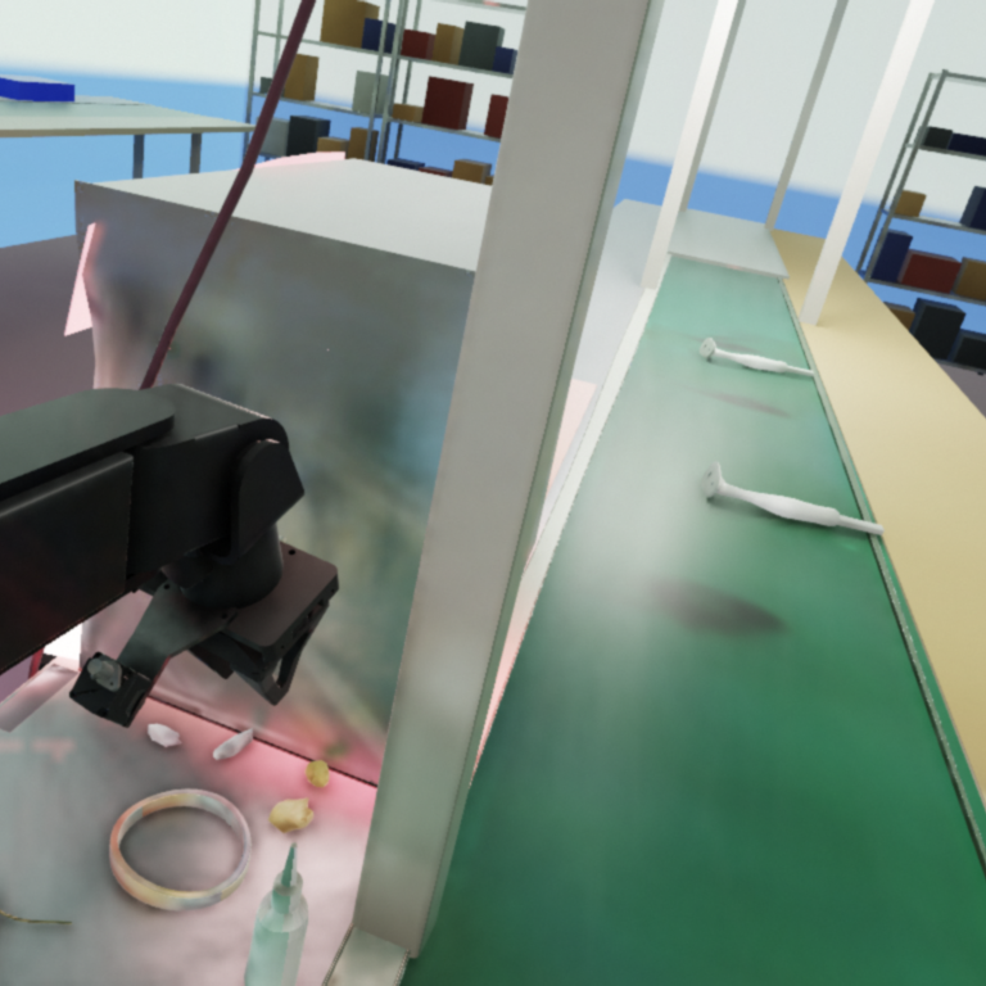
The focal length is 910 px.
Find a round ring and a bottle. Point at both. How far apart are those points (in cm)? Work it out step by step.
Round ring: at (213, 895), depth: about 53.5 cm
Bottle: at (286, 932), depth: about 46.2 cm
Difference in the image plane: about 5.3 cm
Depth difference = 53.5 - 46.2 = 7.3 cm
Straight-line distance = sqrt(difference in the image plane^2 + depth difference^2) = sqrt(5.3^2 + 7.3^2) = 9.0 cm
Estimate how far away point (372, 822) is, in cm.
50.3
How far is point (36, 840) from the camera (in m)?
0.561
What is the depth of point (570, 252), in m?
0.354
